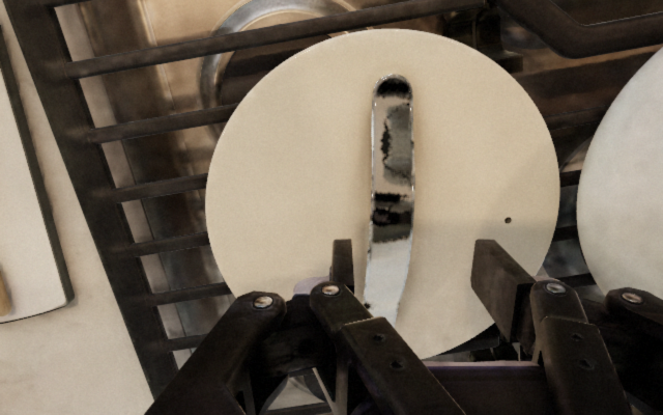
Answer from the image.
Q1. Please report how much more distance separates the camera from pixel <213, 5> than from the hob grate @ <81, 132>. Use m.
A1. 0.039

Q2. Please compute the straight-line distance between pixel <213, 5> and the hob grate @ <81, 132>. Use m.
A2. 0.115

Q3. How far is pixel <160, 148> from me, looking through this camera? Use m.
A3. 0.289

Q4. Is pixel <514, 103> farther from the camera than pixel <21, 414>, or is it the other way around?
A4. pixel <21, 414>

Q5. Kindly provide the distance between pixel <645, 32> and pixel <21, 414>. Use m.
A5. 0.516

